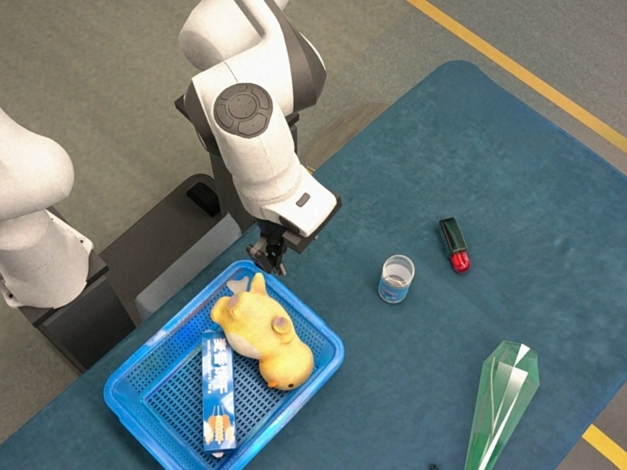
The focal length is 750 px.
If I'm looking through this camera, how far away is the blue basket? Report lengths in cm. Roughly is fine. Spell it out.

one hundred twenty-seven centimetres

Planning a pinch grasp: is the plastic jar narrower than the 10 centimetres finger gap? True or false?

true

